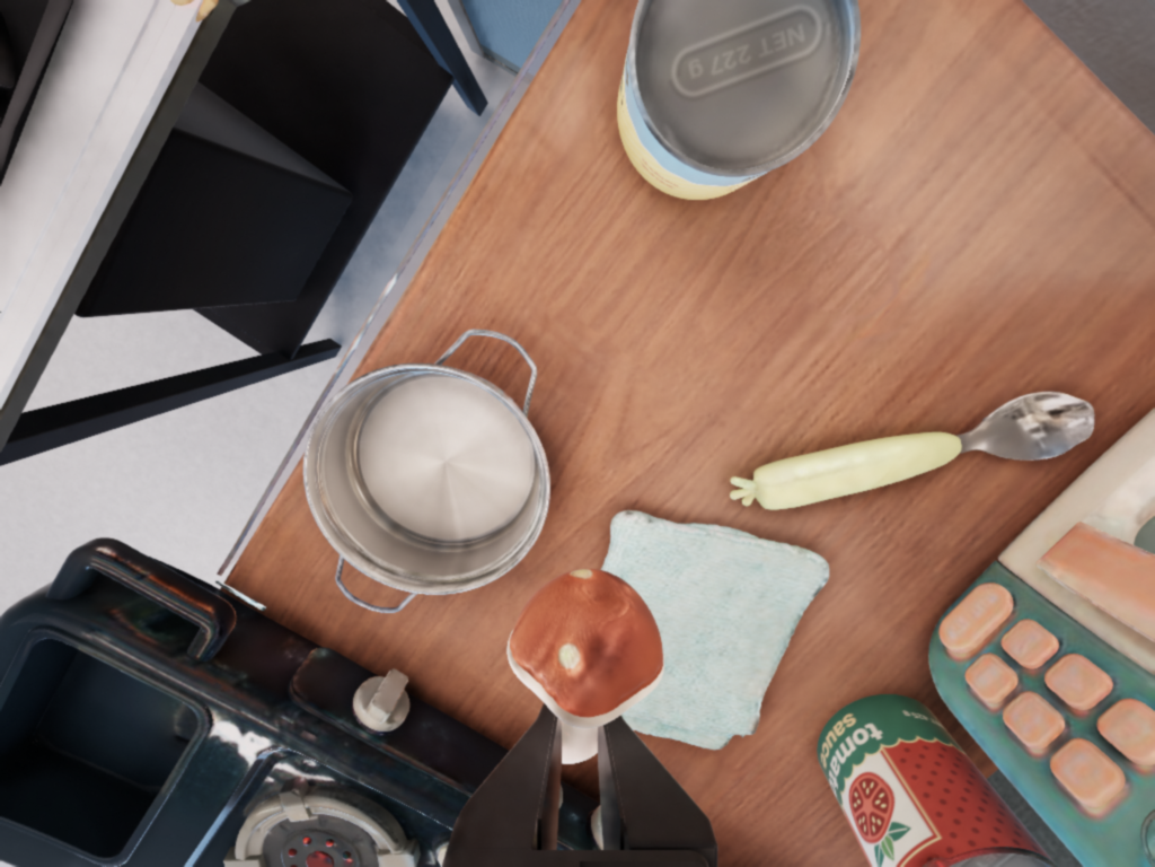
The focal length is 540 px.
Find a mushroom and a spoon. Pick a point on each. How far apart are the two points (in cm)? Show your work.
Mushroom: at (575, 632), depth ≈ 15.8 cm
Spoon: at (1026, 436), depth ≈ 24.2 cm
Offset in the image plane ≈ 20.9 cm
Depth offset = 24.2 − 15.8 = 8.4 cm
Straight-line distance = √(offset in the image plane² + depth offset²) = √(20.9² + 8.4²) = 22.5 cm
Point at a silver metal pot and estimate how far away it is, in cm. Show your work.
Location: (397, 449)
Edges: (313, 515), (537, 436)
Span in the image = √((537 − 313)² + (515 − 436)²) = 238 px
Physical span ≈ 9.9 cm
Depth = focal length × physical span / span in the image = 540 × 9.9 / 238 = 22.5 cm
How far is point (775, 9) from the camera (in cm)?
15.9
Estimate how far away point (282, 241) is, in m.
0.626
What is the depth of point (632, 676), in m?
0.159
